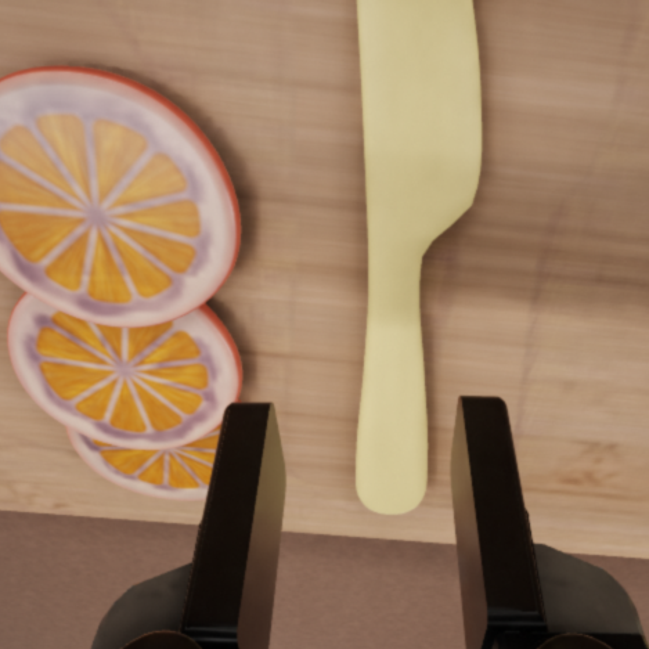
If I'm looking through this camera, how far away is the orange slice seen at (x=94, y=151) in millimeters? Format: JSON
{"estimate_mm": 112}

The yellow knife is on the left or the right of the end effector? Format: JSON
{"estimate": "right"}

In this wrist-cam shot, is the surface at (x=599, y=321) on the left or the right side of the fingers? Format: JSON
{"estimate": "right"}

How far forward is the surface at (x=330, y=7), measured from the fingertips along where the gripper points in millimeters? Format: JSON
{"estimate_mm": 44}

